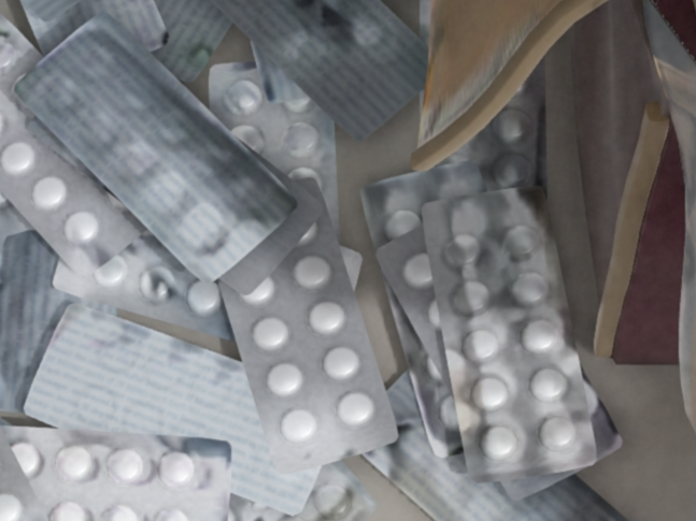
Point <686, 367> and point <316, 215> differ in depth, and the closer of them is point <686, 367>.
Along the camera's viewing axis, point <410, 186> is eighty centimetres out.
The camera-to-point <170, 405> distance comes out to seventy-eight centimetres.
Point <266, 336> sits seventy-eight centimetres from the camera.
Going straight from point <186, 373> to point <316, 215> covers six centimetres.
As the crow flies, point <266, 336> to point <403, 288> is four centimetres.
